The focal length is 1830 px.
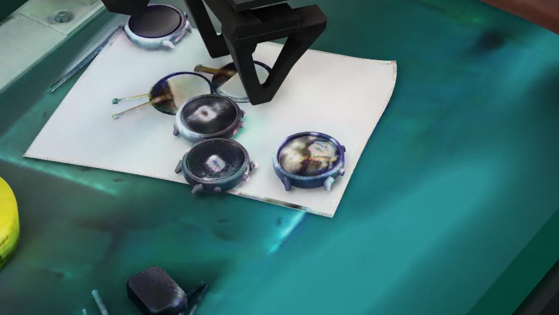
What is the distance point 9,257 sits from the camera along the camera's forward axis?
1136 millimetres

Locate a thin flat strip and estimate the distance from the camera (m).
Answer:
[108, 32], 1.292 m

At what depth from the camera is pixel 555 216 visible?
1.141 metres

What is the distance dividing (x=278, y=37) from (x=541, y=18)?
206 mm

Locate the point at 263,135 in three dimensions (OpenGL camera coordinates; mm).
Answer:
(-10, 14, -1207)

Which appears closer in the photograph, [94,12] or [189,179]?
[189,179]

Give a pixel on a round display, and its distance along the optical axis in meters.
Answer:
[190, 87], 1.243 meters

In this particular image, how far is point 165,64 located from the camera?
4.156ft

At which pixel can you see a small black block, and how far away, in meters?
(146, 288), 1.098 meters

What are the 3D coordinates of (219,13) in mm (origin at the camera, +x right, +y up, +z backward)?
(-38, 91, -1162)

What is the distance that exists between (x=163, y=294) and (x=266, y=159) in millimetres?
140

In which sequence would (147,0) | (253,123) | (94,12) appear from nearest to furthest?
(147,0) → (253,123) → (94,12)

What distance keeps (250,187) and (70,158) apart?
124mm

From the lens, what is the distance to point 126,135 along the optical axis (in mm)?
1215

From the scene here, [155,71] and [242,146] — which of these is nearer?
[242,146]

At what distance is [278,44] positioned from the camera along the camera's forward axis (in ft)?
4.183

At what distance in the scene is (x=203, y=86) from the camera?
1243mm

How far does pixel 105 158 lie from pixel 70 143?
3.0 cm

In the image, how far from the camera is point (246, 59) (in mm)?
1170

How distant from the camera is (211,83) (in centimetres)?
124.7
